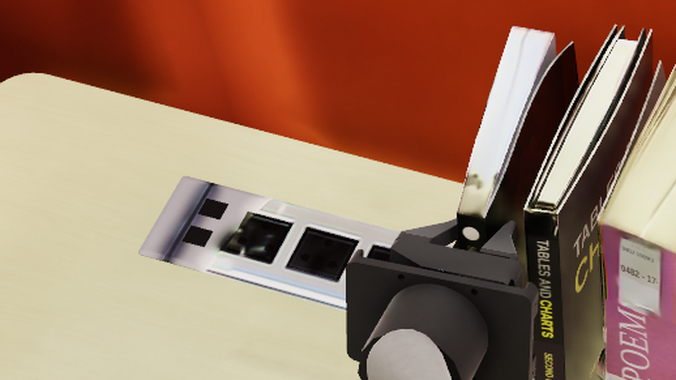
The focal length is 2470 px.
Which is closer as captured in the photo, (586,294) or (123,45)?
(586,294)

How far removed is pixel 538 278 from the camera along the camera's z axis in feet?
4.405

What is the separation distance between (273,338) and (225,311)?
3.9 cm

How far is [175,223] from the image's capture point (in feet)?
5.227

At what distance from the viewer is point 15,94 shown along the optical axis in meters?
1.685

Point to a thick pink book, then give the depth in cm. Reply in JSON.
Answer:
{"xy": [674, 196], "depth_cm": 131.8}

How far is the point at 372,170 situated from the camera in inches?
63.40

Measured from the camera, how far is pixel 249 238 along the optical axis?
1.579 meters

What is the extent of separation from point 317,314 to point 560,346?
0.207 metres

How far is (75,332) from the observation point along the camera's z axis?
154.6cm

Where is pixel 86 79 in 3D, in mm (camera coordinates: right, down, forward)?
(-172, -76, 1698)

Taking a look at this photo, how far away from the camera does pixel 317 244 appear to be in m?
1.571

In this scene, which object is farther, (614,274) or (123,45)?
(123,45)

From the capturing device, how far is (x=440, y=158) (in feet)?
5.256

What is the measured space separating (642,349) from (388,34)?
28.1 cm

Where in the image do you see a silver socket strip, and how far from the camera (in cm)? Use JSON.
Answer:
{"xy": [225, 214], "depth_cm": 159.4}

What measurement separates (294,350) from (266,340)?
0.019m

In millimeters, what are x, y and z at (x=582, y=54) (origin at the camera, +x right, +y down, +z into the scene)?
(146, -81, 1470)
